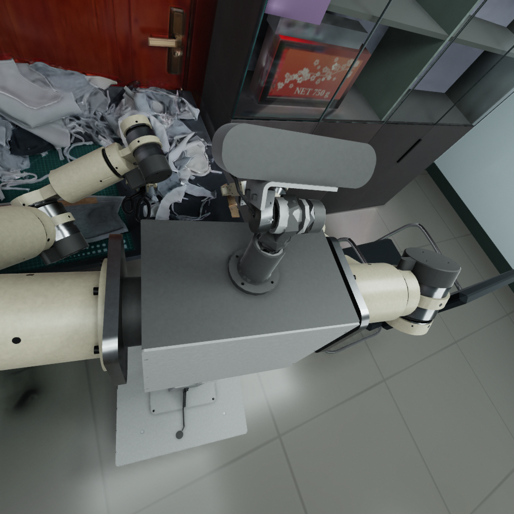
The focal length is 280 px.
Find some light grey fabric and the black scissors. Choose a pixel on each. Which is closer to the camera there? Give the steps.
Light grey fabric: at (45, 106), depth ≈ 93.9 cm
Black scissors: at (142, 197), depth ≈ 84.8 cm
Comparison: 84.8 < 93.9
Closer to the camera: black scissors
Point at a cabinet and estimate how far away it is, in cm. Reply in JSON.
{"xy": [390, 68], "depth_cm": 120.3}
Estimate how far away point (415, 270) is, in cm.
56.8
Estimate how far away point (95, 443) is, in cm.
123.6
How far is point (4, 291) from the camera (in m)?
0.325
